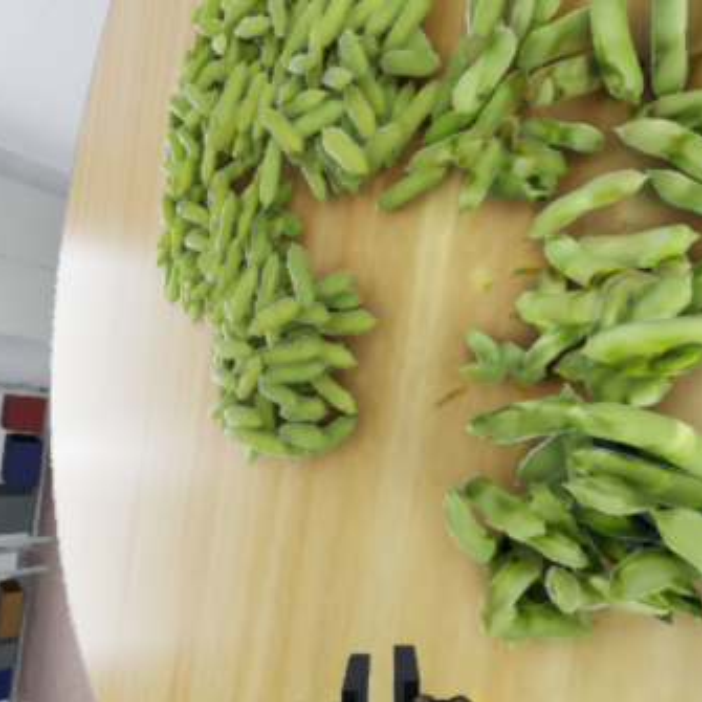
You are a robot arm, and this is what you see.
### Looking at the image, how far left or right of the fingertips is the spot at column 325, row 28? I need it in inches.
1.4 in to the left

### Is the spot at column 256, row 612 less than 4.8 in away from the gripper tips or not? Yes or no?
no

### Across and up/down, how far is the spot at column 445, row 122 from where the TCP is pointing? I need it in inches.
1.2 in to the right, 9.1 in up

### Teleop check — nudging the hand 7 in forward, would it still be short of the spot at column 445, row 122? Yes or no?
no

### As viewed from the wrist camera, by how much is the spot at column 325, row 28 above or below the gripper's line? I need it in inches.
11.9 in up

### Along the approach axis, how far is the spot at column 325, row 28 ahead of the jaws? I need it in inches.
around 5.1 in

